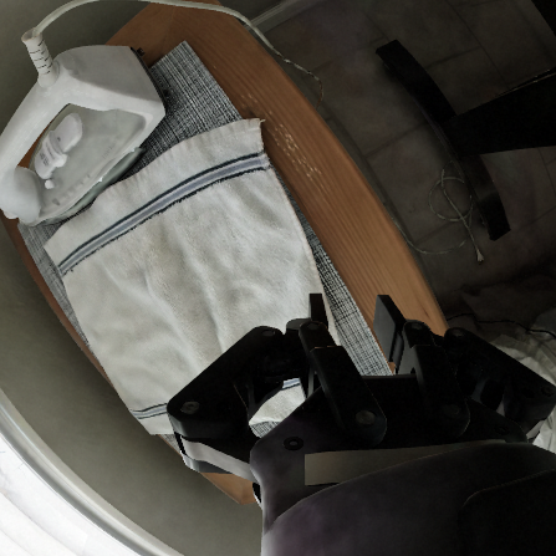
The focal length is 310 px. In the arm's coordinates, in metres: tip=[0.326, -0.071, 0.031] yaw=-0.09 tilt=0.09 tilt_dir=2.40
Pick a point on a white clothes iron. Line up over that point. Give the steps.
White clothes iron: pixel (116, 92)
Going straight down, the gripper lands at: (336, 260)
Offset right in the image ≈ -0.167 m
Offset up in the image ≈ 0.153 m
Image right, in the arm's axes = (cos(yaw), sin(yaw)) = (cos(-0.09), sin(-0.09)) = (0.996, -0.090)
Image up, in the arm's axes = (-sin(yaw), cos(yaw)) = (0.090, 0.996)
Move = offset right × image right + offset up × image up = -0.167 × (0.996, -0.090) + 0.153 × (0.090, 0.996) = (-0.153, 0.167) m
Goal = tip + move = (0.326, -0.071) + (-0.153, 0.167) = (0.173, 0.096) m
Distance to move = √((-0.153)² + 0.167²) = 0.226 m
Lined up to begin with (within 0.02 m)? 0.226 ≥ 0.02, so no
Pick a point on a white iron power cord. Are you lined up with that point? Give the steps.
White iron power cord: pixel (161, 0)
Going straight down, the gripper lands at: (336, 260)
Offset right in the image ≈ -0.118 m
Offset up in the image ≈ 0.206 m
Image right, in the arm's axes = (cos(yaw), sin(yaw)) = (cos(-0.09), sin(-0.09)) = (0.996, -0.090)
Image up, in the arm's axes = (-sin(yaw), cos(yaw)) = (0.090, 0.996)
Move = offset right × image right + offset up × image up = -0.118 × (0.996, -0.090) + 0.206 × (0.090, 0.996) = (-0.099, 0.216) m
Goal = tip + move = (0.326, -0.071) + (-0.099, 0.216) = (0.227, 0.145) m
Distance to move = √((-0.099)² + 0.216²) = 0.238 m
Lined up (within 0.02 m)? 0.238 ≥ 0.02, so no
